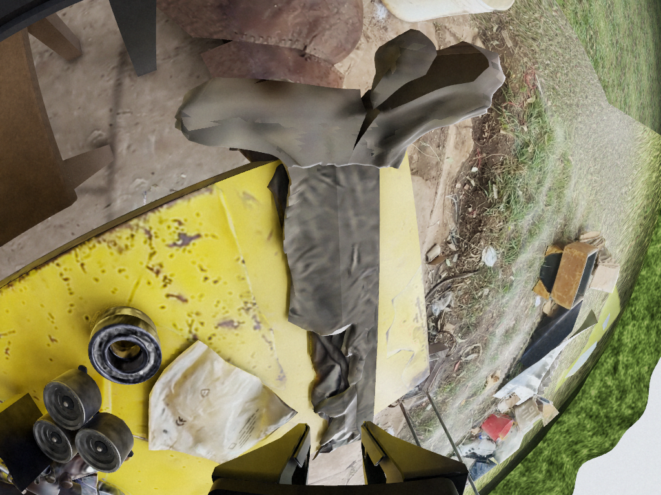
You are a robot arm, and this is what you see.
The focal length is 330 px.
- What's the z-distance of the plastic bag seen at (182,405) from the camera? (Unit: cm) Answer in a sentence.
- It's roughly 24 cm from the lens.
- Can you tell how far the dark grey cylinder seen at (75,398) is from the camera? (Unit: cm) Tell me briefly.
- Close to 16 cm.
- At what distance from the camera does the dark grey cloth rag seen at (323,220) appear? (Unit: cm) Answer in a sentence.
- The dark grey cloth rag seen at (323,220) sits about 24 cm away.
